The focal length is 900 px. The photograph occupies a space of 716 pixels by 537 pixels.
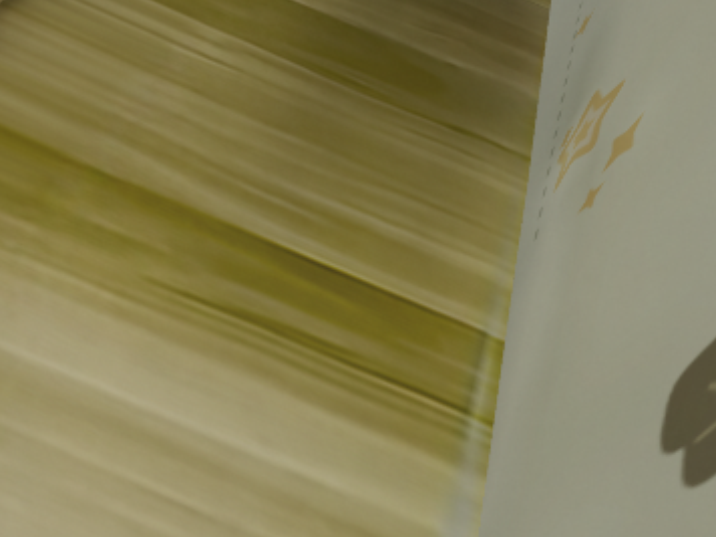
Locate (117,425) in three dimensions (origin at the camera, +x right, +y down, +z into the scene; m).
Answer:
(-0.086, 0.056, 0.310)

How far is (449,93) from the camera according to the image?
1.473 ft

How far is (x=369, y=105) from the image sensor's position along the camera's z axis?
0.428 meters

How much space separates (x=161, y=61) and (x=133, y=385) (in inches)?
6.30

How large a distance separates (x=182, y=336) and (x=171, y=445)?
0.143ft

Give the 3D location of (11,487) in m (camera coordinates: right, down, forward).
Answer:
(-0.116, 0.074, 0.287)

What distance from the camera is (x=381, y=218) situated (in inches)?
15.61

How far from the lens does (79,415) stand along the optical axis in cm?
30.7

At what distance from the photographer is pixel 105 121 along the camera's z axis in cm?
37.5

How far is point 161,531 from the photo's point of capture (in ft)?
0.974

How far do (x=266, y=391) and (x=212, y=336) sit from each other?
3.0 centimetres

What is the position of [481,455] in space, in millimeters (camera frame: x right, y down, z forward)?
(46, 72, 353)

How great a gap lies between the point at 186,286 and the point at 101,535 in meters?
0.103

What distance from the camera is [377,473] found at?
335 mm

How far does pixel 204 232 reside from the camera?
0.363 metres

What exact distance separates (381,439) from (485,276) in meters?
0.094

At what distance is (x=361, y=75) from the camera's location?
0.437m
